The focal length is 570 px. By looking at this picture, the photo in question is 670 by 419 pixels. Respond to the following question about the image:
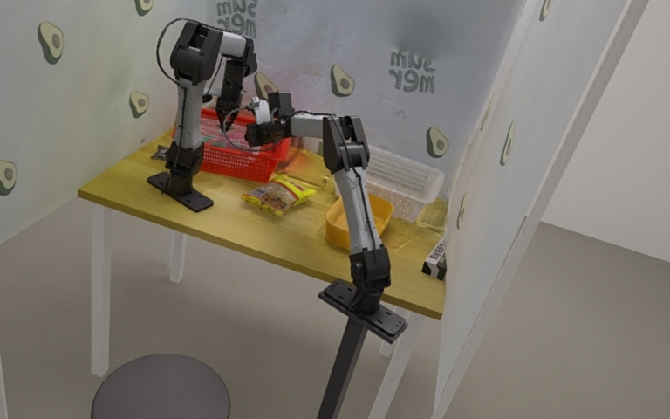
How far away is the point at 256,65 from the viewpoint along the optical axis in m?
1.730

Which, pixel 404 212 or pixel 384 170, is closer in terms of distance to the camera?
pixel 404 212

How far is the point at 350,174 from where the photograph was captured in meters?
1.311

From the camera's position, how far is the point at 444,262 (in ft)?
5.035

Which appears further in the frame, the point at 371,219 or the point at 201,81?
the point at 201,81

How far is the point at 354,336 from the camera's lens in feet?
4.543

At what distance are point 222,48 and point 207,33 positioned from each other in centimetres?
6.8

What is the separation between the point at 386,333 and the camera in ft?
4.286

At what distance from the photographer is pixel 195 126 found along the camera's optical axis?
149.7cm

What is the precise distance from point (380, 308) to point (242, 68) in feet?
2.585

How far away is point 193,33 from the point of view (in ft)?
4.572

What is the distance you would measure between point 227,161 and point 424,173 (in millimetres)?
631

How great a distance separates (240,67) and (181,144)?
0.294 metres

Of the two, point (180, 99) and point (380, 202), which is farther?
point (380, 202)

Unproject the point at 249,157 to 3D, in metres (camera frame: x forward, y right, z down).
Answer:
(1.679, -0.248, -0.152)

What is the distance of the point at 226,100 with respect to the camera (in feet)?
5.465

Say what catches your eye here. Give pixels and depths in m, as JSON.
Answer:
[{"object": "yellow pasta bag", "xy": [267, 197], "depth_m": 1.604}, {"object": "noodle box", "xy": [435, 262], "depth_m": 1.527}, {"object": "white plastic basket", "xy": [406, 211], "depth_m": 1.713}, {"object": "red plastic basket", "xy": [256, 171], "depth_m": 1.718}]

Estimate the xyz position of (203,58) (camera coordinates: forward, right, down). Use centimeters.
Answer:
(137.4, -31.4, -36.0)
